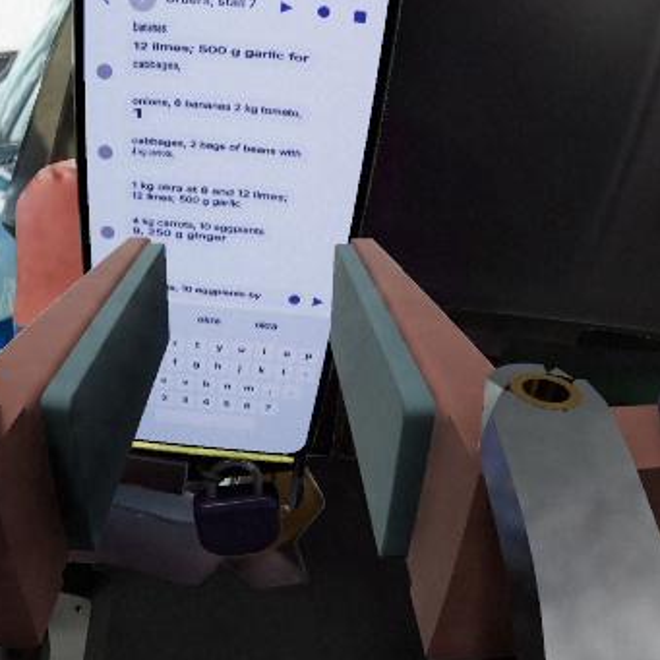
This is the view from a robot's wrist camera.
How far do you reckon the point at (343, 14) is from the dark padlock @ (229, 515)? No need to be exact. Write numbers in words. seventeen centimetres
Give me the range from the camera to the dark padlock @ (229, 515). No need to be exact. Write numbers in words. twenty-one centimetres
Can you tell how far the point at (417, 179) is from the camera? No need to be exact. Write numbers in words. sixteen centimetres
Give the depth of the point at (244, 570) relative to the camera. No need to be exact. Write numbers in words. forty-three centimetres
The point at (109, 366) and the point at (631, 252): how much farther off is the second one? No need to be exact. Write numbers in words. twelve centimetres
